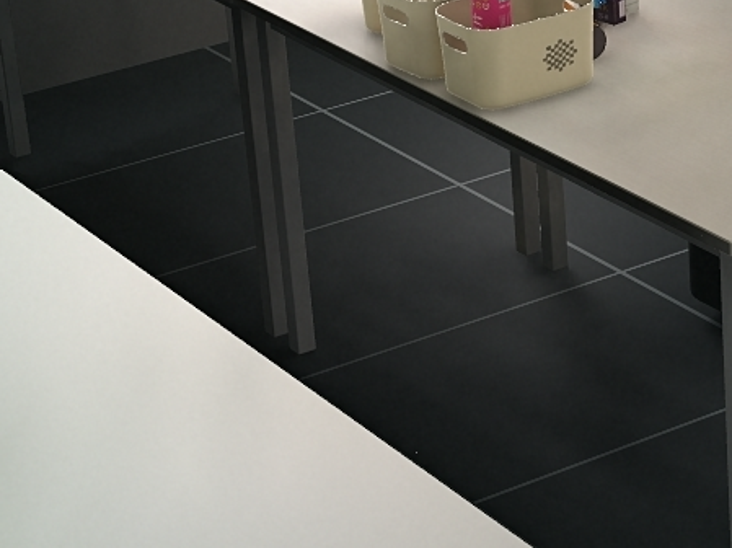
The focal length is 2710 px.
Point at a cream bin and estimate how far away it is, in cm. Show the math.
Position in the image: (519, 69)
Edges: (442, 55), (593, 43)
Apparent size = sqrt((593 - 442)^2 + (55 - 43)^2) = 151 px
True size ≈ 25.2 cm
Distance = focal length * true size / apparent size = 2710 * 25.2 / 151 = 452.3 cm
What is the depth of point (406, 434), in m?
5.045
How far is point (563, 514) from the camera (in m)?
4.730
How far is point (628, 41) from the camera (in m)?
4.752
